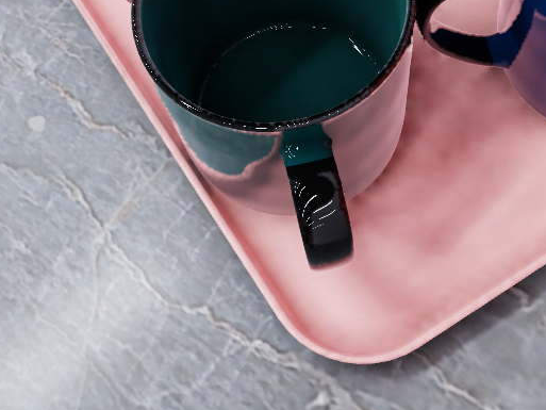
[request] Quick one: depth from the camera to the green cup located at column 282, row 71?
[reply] roughly 0.403 m
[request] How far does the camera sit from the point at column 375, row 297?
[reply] roughly 0.375 m
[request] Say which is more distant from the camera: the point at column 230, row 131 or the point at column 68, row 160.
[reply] the point at column 68, row 160
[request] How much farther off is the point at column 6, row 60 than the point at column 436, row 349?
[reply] roughly 0.059 m
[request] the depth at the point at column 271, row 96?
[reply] roughly 0.399 m
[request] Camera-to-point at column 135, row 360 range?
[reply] roughly 0.380 m
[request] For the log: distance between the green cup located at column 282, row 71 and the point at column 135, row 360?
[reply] roughly 0.122 m
